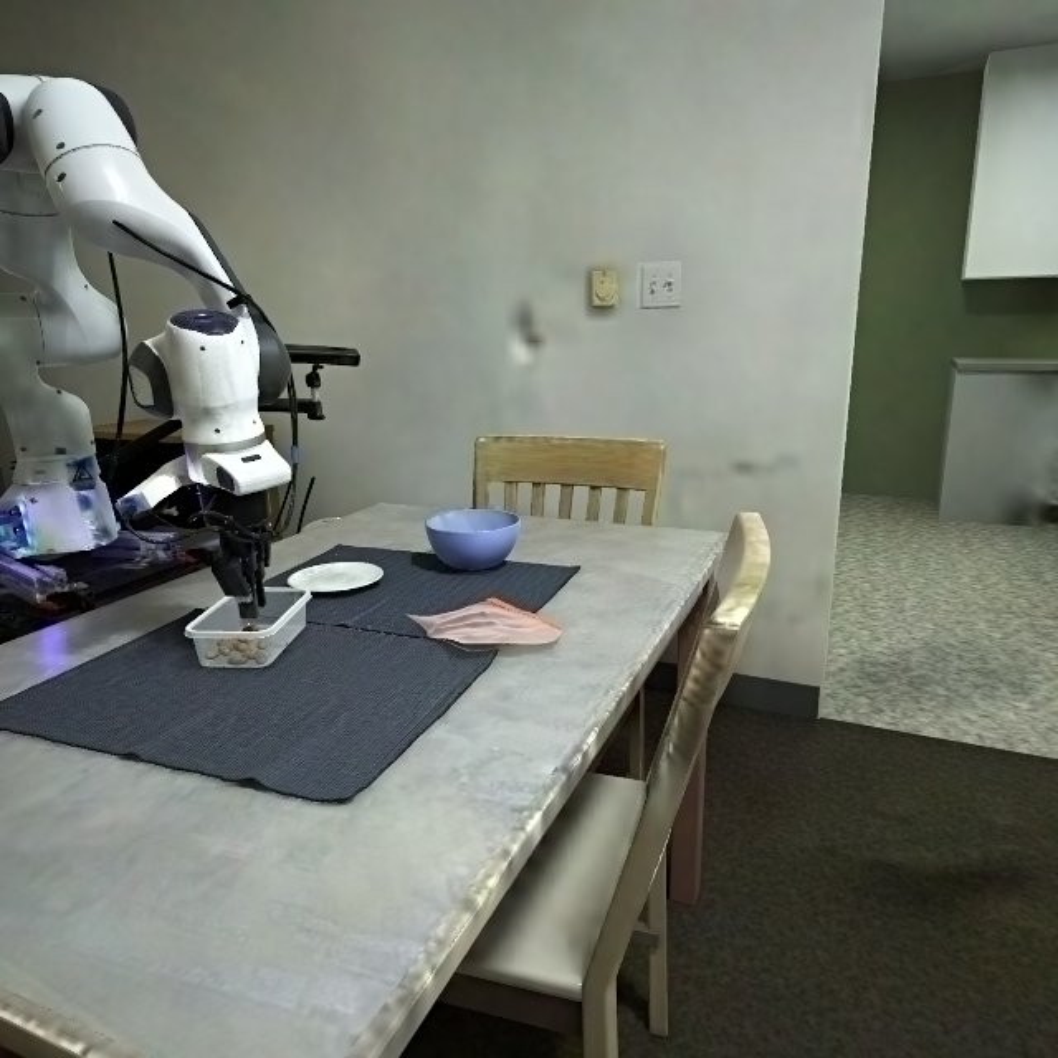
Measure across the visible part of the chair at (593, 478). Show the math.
Actual size ~ 41.3 cm
Edges: (474, 471), (662, 483)
Size in the image = sqrt((662 - 474)**2 + (483 - 471)**2) = 188 px
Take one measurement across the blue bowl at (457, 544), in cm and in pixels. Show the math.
Actual size ~ 13.6 cm
Edges: (428, 539), (517, 539)
Size in the image = 517 - 428 = 89 px
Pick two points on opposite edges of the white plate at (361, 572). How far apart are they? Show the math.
Actual size ~ 13.9 cm
Edges: (287, 583), (383, 571)
Size in the image = sqrt((383 - 287)**2 + (583 - 571)**2) = 97 px
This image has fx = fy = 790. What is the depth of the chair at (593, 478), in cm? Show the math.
Distance = focal length * actual size / size in the image = 790 * 41.3 / 188 = 173.5 cm
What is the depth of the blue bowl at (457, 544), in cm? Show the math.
Distance = focal length * actual size / size in the image = 790 * 13.6 / 89 = 120.7 cm
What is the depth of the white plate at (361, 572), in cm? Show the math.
Distance = focal length * actual size / size in the image = 790 * 13.9 / 97 = 113.2 cm
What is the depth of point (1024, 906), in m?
1.56
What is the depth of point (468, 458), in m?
2.57
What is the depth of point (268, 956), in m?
0.49
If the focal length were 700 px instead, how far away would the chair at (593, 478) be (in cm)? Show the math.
Distance = focal length * actual size / size in the image = 700 * 41.3 / 188 = 153.8 cm
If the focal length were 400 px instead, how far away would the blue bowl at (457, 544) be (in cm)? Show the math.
Distance = focal length * actual size / size in the image = 400 * 13.6 / 89 = 61.1 cm
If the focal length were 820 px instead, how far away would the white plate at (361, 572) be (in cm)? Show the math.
Distance = focal length * actual size / size in the image = 820 * 13.9 / 97 = 117.5 cm
